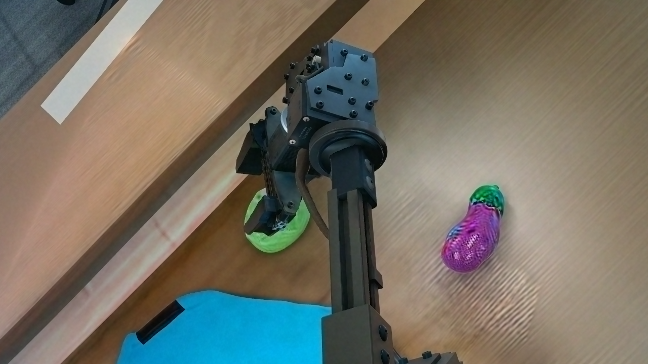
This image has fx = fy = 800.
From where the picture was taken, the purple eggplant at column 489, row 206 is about 590mm away.
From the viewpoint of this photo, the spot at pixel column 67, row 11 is 2267mm away.
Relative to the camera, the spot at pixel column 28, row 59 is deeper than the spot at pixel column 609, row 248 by 1692mm.
